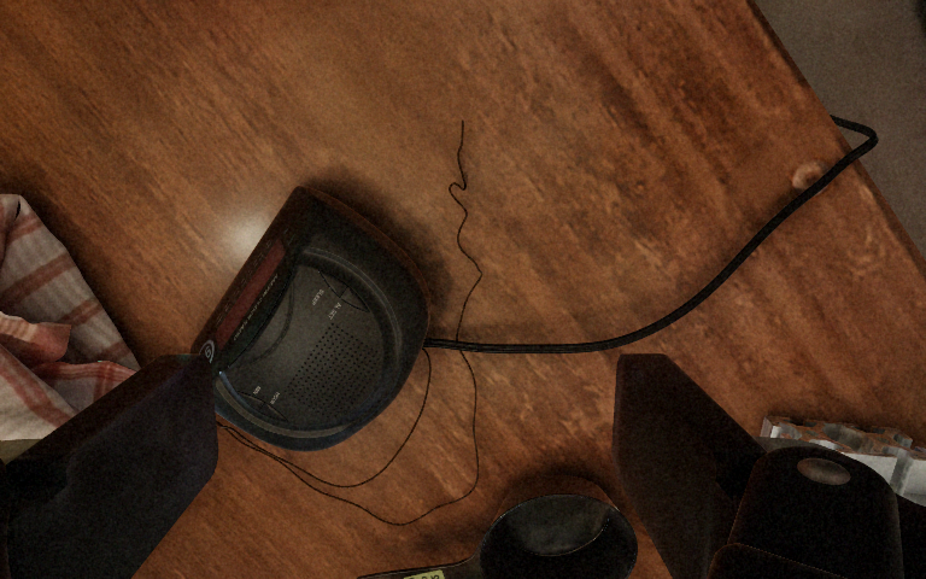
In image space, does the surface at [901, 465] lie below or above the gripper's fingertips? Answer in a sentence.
In the picture, the surface at [901, 465] is below the gripper's fingertips.

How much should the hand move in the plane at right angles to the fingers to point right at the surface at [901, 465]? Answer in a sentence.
Lining up the fingers on the surface at [901, 465] means moving them 253 mm right and 128 mm down.

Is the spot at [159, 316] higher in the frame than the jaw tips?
Yes.

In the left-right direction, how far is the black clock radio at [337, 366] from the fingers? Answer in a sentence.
The lateral move that lines the hand up with the black clock radio at [337, 366] is 56 mm left.

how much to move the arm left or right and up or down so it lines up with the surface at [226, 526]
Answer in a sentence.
Aiming the tool tip at the surface at [226, 526] without moving forward requires 149 mm left and 200 mm down.

